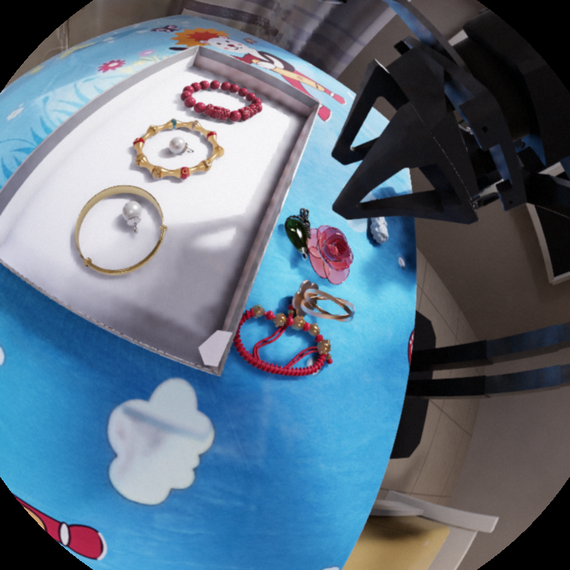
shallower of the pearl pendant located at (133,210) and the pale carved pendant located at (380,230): the pearl pendant
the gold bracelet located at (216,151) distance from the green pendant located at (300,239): 10.0 centimetres
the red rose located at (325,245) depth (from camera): 18.1 centimetres
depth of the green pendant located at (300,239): 17.6 centimetres
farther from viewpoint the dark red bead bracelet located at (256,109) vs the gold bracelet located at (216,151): the dark red bead bracelet
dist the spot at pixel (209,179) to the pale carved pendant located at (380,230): 17.2 centimetres
